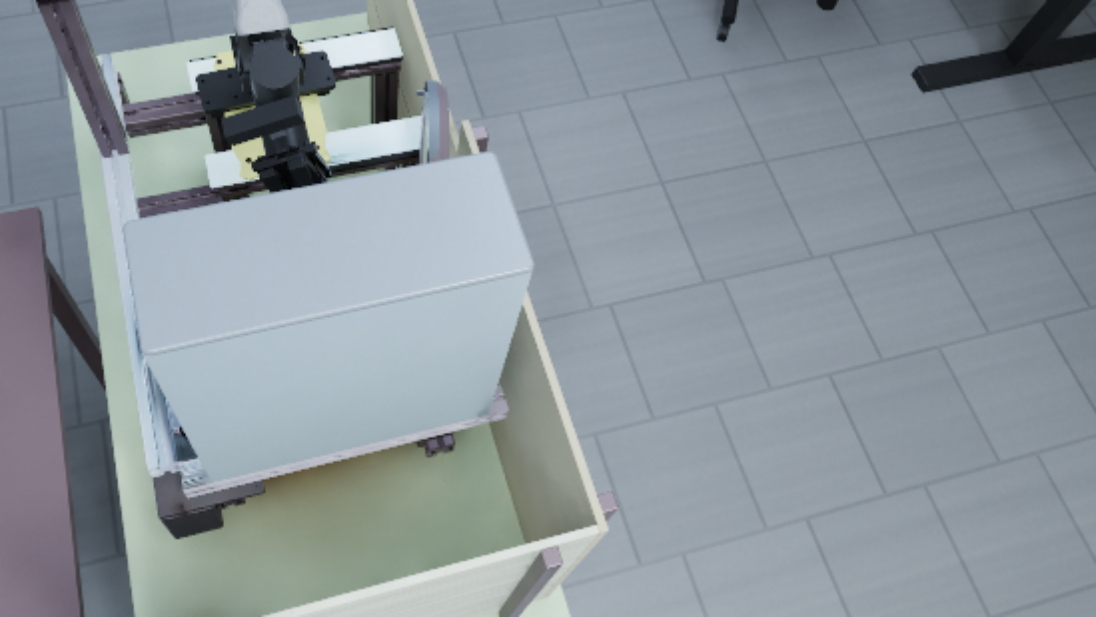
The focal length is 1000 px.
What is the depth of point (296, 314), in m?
0.929
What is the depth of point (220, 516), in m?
1.404
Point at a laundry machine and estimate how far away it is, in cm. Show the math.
Pixel: (346, 332)
Edge pixels: (144, 357), (528, 280)
Size in pixels = sqrt((528 - 144)^2 + (357 - 280)^2) = 392 px
Physical size: about 37.2 cm
Distance = focal length * physical size / size in pixels = 1000 * 37.2 / 392 = 94.9 cm
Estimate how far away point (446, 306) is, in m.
0.999
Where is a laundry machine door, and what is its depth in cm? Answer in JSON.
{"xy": [436, 108], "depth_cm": 122.5}
